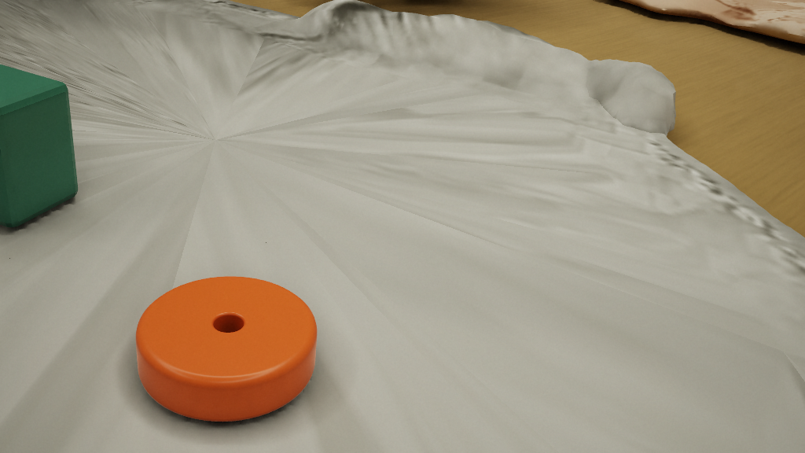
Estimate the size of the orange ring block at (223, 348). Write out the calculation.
Real span ≈ 3.4 cm
Opposite edges: (136, 348), (315, 348)
Span in the image = 315 − 136 = 179 px
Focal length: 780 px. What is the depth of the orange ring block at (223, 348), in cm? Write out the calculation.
Depth = focal length × real span / span in the image = 780 × 3.4 / 179 = 14.8 cm
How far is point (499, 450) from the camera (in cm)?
15.3
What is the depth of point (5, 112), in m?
0.186
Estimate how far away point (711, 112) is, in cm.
35.2
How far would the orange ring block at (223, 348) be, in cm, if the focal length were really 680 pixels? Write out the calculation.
Depth = focal length × real span / span in the image = 680 × 3.4 / 179 = 12.9 cm
